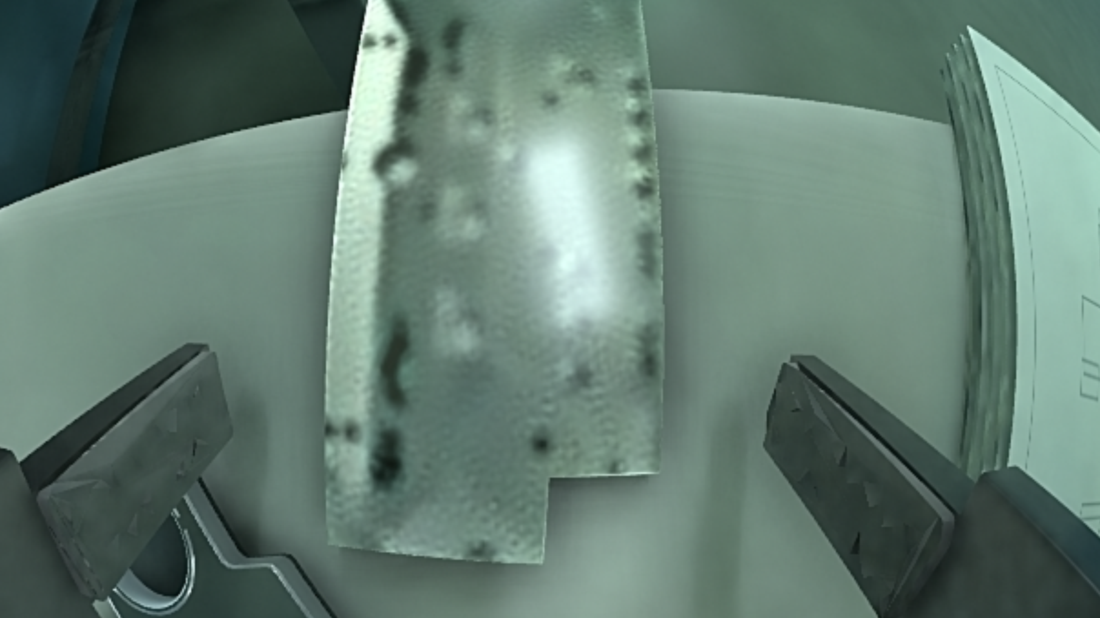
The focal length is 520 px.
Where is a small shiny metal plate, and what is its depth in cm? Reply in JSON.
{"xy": [525, 298], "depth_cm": 8.6}
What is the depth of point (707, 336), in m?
0.093
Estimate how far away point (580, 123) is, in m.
0.090
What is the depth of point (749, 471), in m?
0.091
